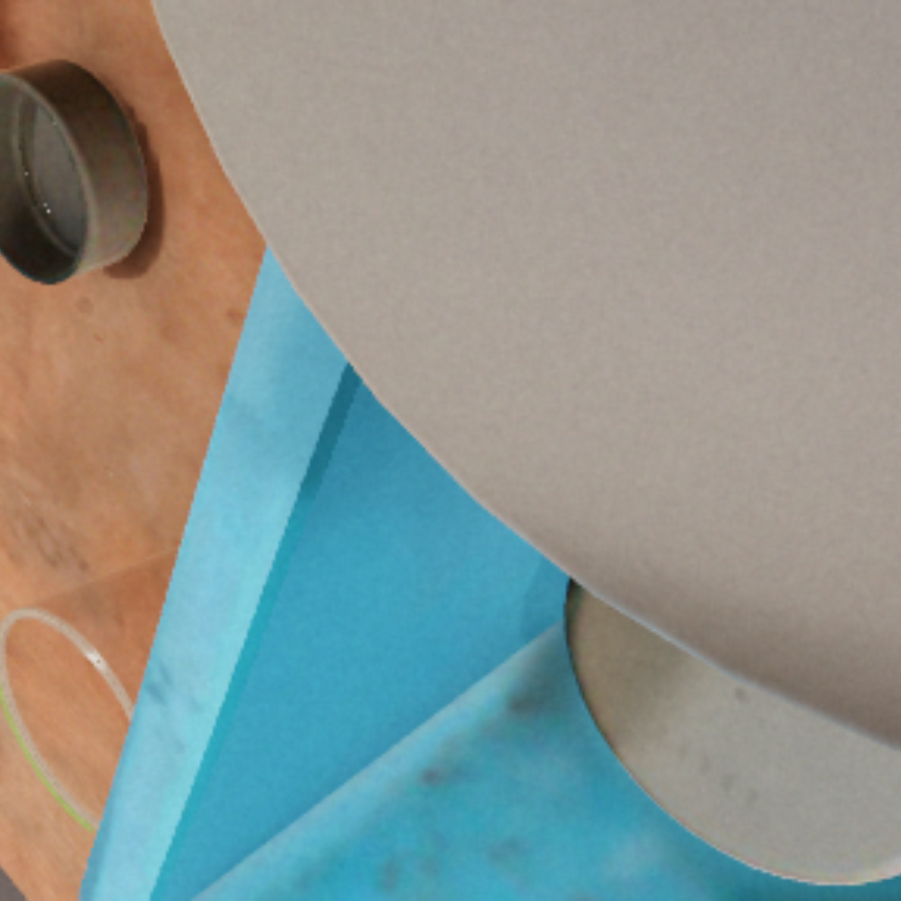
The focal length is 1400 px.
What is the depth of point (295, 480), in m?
0.201
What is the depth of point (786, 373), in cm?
7.1
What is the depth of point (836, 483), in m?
0.072
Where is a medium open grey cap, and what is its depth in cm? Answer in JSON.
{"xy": [39, 208], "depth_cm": 66.5}
